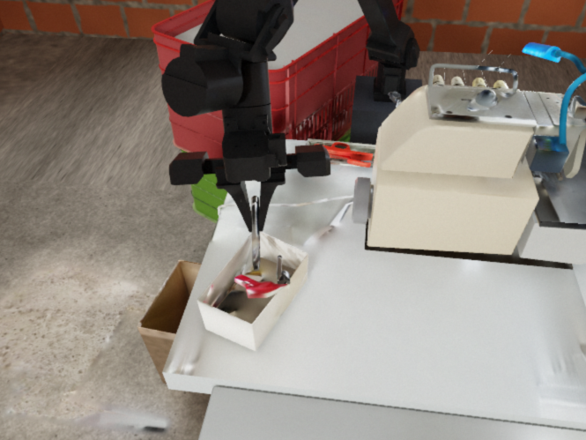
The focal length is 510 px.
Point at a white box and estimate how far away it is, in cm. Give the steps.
Location: (238, 293)
Opposite edges: (219, 335), (286, 243)
Size in pixels = √((286 - 219)² + (335 - 243)²) = 114 px
Real size ≈ 14.4 cm
Distance = focal length · real size / size in pixels = 510 · 14.4 / 114 = 64.4 cm
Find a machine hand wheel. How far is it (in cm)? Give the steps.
Location: (364, 183)
Opposite edges: (360, 223), (365, 177)
Size in pixels = √((365 - 360)² + (223 - 177)²) = 46 px
Real size ≈ 6.4 cm
Distance = focal length · real size / size in pixels = 510 · 6.4 / 46 = 71.0 cm
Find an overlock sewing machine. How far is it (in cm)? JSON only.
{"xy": [472, 172], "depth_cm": 65.5}
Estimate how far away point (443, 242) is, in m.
0.709
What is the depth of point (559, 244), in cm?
67.0
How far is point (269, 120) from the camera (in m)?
0.584
